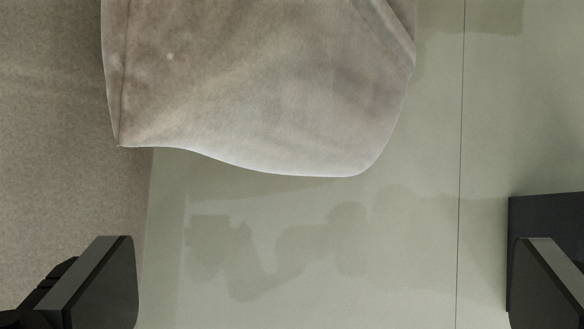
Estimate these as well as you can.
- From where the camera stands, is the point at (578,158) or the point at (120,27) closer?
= point at (120,27)
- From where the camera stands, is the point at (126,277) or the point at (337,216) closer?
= point at (126,277)
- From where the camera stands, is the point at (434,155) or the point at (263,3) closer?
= point at (263,3)
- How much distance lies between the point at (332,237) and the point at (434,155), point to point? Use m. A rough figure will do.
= 0.16
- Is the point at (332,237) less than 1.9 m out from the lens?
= Yes.
